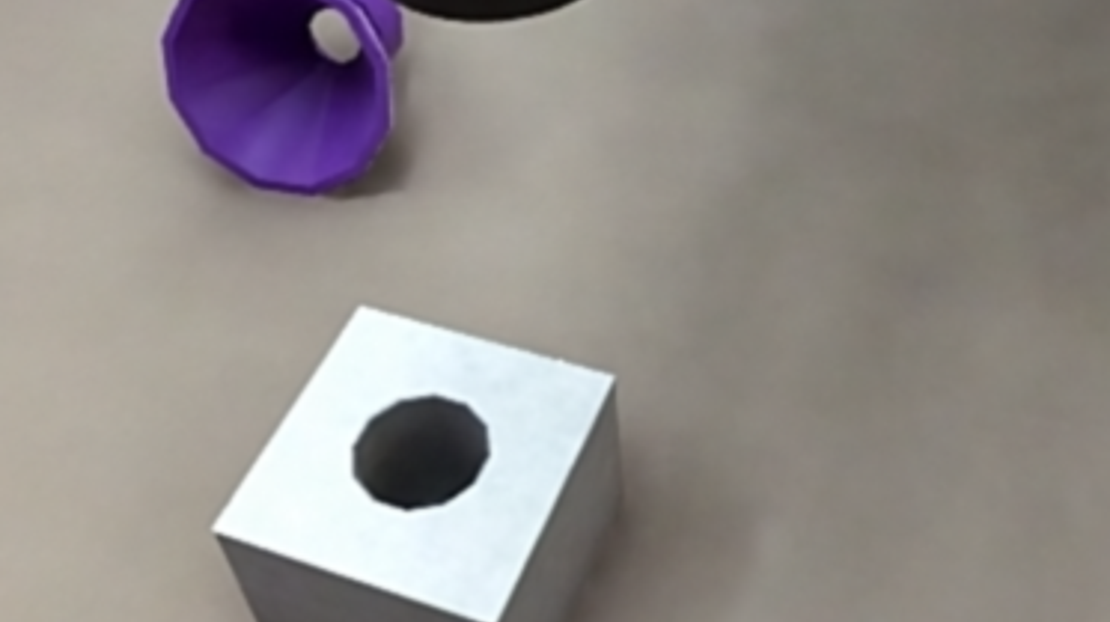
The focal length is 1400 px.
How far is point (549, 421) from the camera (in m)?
0.254
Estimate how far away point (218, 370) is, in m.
0.320
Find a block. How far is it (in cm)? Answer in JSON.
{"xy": [465, 602], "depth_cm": 23.0}
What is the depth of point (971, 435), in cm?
29.5
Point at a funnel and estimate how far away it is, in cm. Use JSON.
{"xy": [296, 93], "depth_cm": 37.2}
